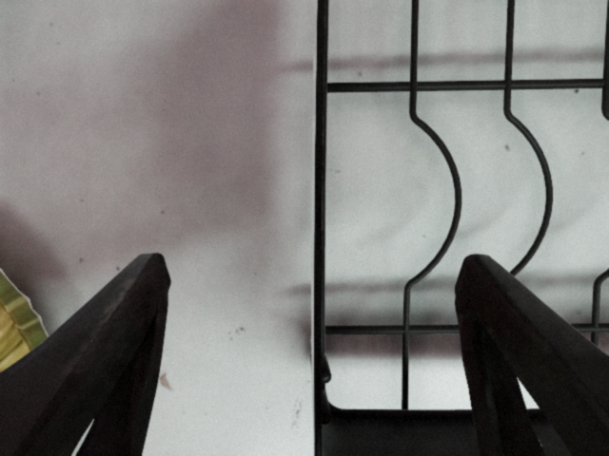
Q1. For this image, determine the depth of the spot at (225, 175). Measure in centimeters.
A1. Estimated at 18.5 cm.

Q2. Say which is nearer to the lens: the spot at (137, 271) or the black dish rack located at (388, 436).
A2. Should be the spot at (137, 271).

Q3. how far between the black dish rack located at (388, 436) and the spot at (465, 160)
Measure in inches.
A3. 4.4 in

